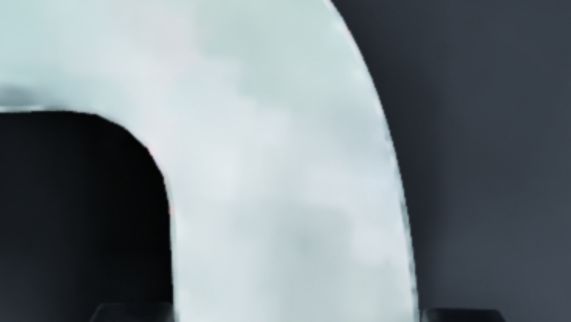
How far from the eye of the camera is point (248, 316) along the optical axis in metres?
0.100

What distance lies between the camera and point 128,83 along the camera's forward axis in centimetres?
9.7

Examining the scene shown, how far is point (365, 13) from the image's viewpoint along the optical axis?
5.04 inches

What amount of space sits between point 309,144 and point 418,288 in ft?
0.131

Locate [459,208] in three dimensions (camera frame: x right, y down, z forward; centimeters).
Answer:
(1.9, 0.5, 13.2)

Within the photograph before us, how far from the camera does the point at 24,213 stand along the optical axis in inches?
5.12

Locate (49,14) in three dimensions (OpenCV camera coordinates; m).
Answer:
(-0.018, -0.011, 0.096)

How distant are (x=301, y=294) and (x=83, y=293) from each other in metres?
0.039

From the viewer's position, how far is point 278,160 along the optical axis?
0.098m

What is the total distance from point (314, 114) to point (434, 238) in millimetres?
39

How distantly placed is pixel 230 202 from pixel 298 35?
0.014 metres

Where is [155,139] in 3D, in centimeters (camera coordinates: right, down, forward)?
(-1.0, -0.2, 9.8)

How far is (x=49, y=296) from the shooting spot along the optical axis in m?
0.132

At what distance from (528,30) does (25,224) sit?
0.057 metres

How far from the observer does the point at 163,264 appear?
131 mm

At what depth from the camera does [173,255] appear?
100mm

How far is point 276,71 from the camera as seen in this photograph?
97 millimetres
